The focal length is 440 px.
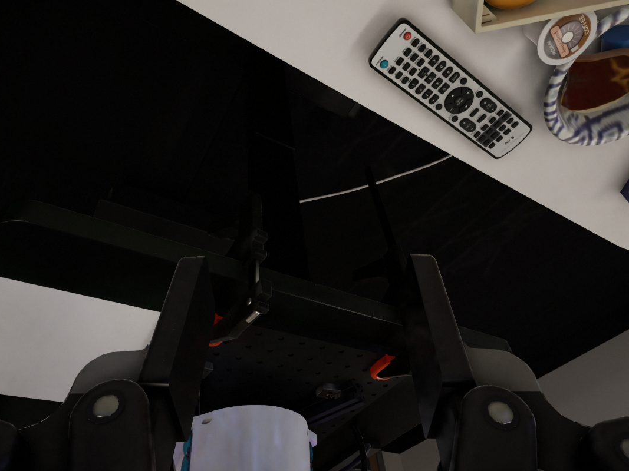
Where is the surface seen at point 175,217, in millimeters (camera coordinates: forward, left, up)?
(1253, 393, 51)

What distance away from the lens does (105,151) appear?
1310 millimetres

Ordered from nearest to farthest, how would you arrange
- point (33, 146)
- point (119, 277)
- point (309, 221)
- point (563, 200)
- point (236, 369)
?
point (119, 277) < point (236, 369) < point (563, 200) < point (33, 146) < point (309, 221)

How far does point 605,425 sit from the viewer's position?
70 millimetres

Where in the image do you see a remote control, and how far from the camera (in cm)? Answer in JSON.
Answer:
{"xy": [453, 95], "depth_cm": 44.3}

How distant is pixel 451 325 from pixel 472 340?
0.505 meters

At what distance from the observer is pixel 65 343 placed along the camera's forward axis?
44.9 centimetres

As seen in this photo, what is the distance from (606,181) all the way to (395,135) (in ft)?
2.761

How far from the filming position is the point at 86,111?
121.7 cm

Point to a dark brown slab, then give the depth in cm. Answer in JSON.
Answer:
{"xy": [600, 70], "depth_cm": 43.2}

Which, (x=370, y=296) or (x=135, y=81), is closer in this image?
(x=135, y=81)

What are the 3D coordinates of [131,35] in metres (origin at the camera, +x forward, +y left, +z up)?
(1.093, 0.451, 0.494)

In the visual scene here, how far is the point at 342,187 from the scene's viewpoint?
149.9 cm

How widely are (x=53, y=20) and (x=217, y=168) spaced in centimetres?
51.1

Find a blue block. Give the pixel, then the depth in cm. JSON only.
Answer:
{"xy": [618, 40], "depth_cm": 41.8}

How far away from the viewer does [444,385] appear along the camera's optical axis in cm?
8.1

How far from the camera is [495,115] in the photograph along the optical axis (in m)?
0.466

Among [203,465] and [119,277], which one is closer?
[119,277]

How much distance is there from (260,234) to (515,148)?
0.325 m

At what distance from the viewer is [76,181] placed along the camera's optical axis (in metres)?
1.372
